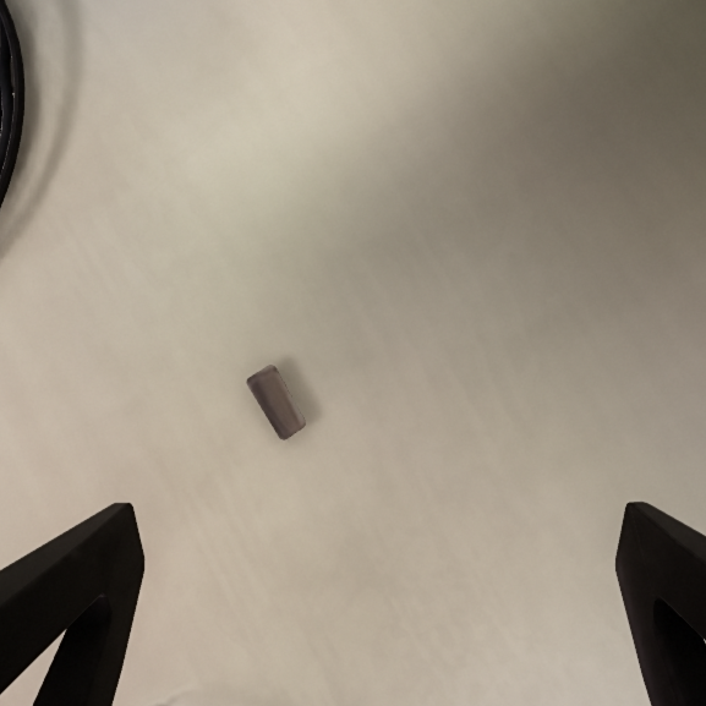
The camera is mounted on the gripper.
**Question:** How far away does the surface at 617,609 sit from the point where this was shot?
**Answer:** Close to 178 mm.

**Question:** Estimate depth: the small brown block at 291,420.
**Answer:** Close to 186 mm.

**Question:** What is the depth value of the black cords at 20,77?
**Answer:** Depth: 197 mm.

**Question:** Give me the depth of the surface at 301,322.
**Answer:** Estimated at 192 mm.

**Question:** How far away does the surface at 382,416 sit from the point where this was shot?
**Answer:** Close to 188 mm.

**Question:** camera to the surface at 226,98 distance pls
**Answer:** Looks like 203 mm.

